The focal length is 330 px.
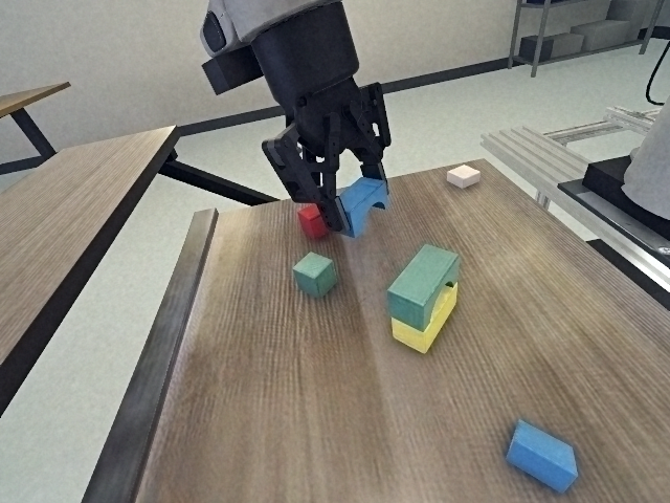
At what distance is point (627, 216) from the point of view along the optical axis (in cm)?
33.9

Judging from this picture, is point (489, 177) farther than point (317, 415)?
Yes

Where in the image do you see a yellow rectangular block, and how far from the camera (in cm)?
(416, 337), 25.3 cm

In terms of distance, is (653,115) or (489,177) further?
(653,115)

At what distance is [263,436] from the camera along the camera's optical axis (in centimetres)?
23.2

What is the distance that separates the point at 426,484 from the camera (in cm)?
19.5

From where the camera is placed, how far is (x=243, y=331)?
30.8cm

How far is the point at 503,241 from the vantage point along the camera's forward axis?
34.4cm

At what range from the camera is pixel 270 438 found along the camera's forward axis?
230mm

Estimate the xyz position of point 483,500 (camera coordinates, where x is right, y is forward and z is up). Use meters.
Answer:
(0.084, 0.185, -0.140)

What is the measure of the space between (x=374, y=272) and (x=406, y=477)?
18.1 cm

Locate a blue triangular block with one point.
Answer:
(529, 449)

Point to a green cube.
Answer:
[319,274]

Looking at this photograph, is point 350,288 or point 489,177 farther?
point 489,177

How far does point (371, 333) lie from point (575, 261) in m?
0.205

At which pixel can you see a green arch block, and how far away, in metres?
(427,270), 0.246 metres

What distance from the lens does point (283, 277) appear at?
35.8cm

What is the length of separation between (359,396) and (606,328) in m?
0.196

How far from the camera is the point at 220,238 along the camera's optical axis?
43.8 cm

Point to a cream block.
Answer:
(469, 175)

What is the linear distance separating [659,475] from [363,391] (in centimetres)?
17.1

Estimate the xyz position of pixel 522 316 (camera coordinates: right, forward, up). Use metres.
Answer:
(0.155, 0.271, -0.054)
